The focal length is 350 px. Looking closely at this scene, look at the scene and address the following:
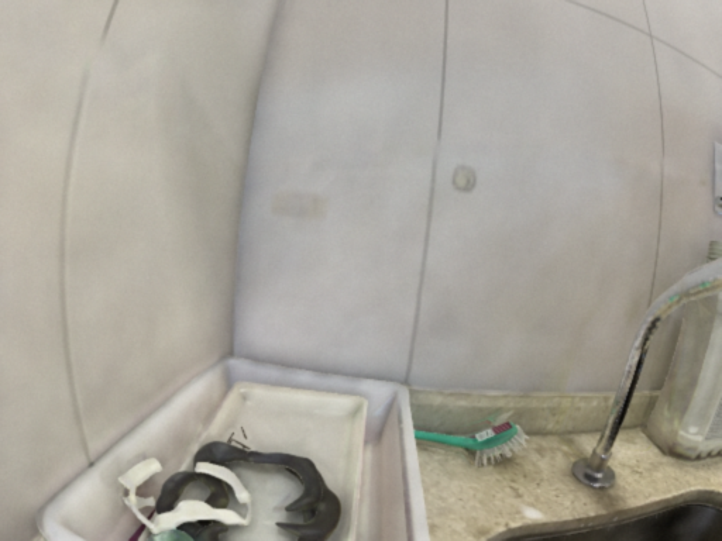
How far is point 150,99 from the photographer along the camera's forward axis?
0.638ft

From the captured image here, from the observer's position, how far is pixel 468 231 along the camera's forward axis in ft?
1.251

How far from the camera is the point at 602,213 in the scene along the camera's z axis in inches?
14.45

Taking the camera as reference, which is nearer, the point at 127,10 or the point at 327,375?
the point at 127,10

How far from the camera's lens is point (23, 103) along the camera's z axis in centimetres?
9.7

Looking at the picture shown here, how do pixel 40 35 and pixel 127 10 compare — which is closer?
pixel 40 35

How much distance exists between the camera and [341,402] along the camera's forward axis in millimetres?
332

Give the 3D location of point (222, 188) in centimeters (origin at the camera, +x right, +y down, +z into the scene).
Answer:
(-14.1, -8.4, 33.4)

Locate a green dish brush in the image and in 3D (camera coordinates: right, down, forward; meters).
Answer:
(482,441), at (0.129, 0.181, 0.329)

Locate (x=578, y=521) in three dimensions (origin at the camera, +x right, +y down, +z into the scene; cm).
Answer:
(20.6, 23.8, 23.0)

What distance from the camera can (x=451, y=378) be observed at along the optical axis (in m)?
0.401

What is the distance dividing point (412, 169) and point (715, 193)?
49.7cm

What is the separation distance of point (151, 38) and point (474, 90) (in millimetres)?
337

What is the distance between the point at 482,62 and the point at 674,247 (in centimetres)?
37.0

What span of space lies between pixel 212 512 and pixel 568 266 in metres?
0.435

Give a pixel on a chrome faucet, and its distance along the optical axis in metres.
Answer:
[680, 292], 0.214 metres

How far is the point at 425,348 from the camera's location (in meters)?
0.399

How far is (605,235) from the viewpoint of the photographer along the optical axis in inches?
14.56
